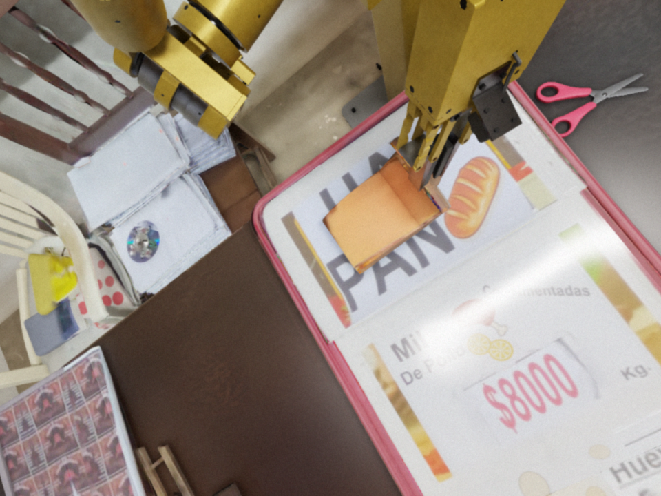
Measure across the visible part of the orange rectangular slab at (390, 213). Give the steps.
True size ≈ 10.8 cm
Opposite edges: (365, 181), (410, 238)
Size in the image = √((410 - 365)² + (238 - 181)²) = 73 px
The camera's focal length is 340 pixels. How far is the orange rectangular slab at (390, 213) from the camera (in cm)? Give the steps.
Distance = focal length × true size / size in the image = 340 × 10.8 / 73 = 50.3 cm
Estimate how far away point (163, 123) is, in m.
0.967
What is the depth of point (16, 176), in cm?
113.3
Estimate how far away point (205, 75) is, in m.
0.440
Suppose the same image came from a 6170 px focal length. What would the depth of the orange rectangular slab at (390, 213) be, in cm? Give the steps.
Distance = focal length × true size / size in the image = 6170 × 10.8 / 73 = 912.8 cm
